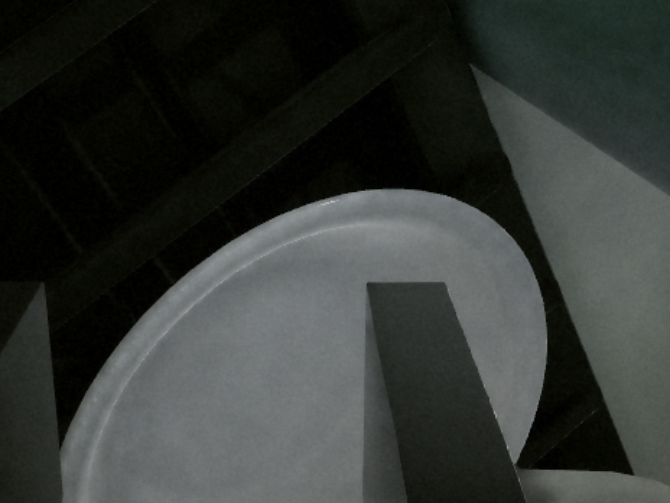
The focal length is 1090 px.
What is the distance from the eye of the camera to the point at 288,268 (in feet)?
0.88

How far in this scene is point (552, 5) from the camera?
0.779ft

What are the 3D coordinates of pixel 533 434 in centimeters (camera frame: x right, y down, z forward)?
(6.4, 5.9, 35.5)

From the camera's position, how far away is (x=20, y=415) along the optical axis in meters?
0.08

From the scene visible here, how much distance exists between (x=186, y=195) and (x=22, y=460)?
0.17 meters

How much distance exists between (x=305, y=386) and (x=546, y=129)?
0.391 feet

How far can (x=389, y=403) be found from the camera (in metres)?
0.07

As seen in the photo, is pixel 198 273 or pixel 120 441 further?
pixel 120 441

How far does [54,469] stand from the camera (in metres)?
0.09

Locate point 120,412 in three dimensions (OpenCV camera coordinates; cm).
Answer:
(-5.1, 3.8, 25.7)

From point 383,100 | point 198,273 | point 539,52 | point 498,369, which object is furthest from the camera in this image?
point 383,100

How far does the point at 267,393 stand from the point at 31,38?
11.4cm

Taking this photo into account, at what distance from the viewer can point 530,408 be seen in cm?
29.5

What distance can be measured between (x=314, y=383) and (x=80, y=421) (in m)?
0.09

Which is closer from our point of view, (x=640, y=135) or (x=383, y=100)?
(x=640, y=135)

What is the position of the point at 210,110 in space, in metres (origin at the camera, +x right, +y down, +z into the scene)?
(-0.033, -0.037, 0.285)

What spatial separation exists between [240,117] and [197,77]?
0.058 feet

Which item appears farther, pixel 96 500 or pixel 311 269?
pixel 311 269

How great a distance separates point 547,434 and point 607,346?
62mm

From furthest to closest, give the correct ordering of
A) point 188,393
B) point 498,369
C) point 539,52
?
point 498,369 → point 188,393 → point 539,52

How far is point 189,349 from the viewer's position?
10.40 inches

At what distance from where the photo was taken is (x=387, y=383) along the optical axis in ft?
0.24

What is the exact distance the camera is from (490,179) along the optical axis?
299mm
